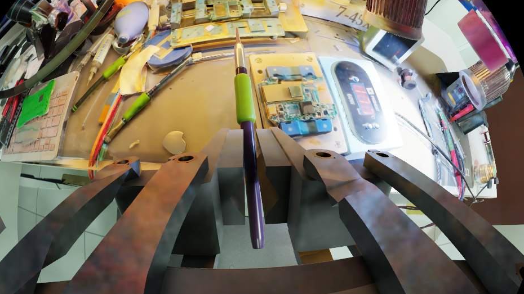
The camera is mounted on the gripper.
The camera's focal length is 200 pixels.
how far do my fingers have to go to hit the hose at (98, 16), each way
left 21.7 centimetres, up 17.6 centimetres, forward 15.0 centimetres

